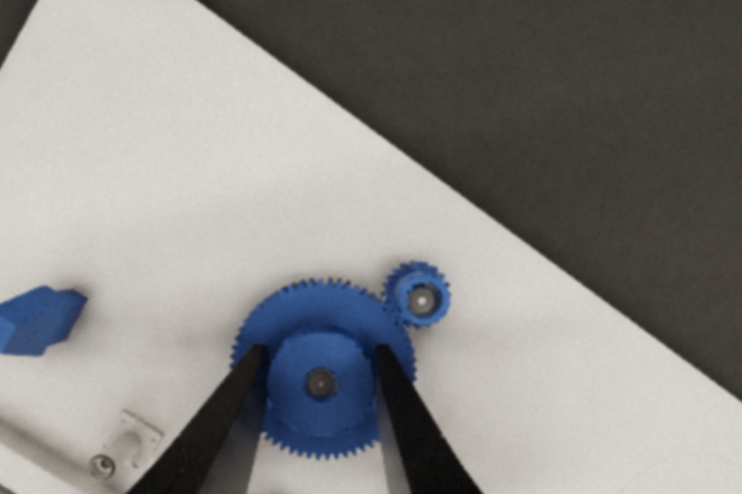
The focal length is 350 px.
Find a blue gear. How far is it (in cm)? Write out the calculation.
Location: (432, 317)
Endpoints: (392, 317), (439, 271)
Size in pixels = sqrt((439 - 392)^2 + (317 - 271)^2) = 66 px
Actual size ≈ 2.1 cm
Distance = focal length * actual size / size in pixels = 350 * 2.1 / 66 = 11.1 cm
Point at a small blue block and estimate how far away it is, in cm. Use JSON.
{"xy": [40, 307], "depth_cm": 10.6}
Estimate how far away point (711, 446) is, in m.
0.13
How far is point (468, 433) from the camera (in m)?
0.13
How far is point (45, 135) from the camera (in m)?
0.12
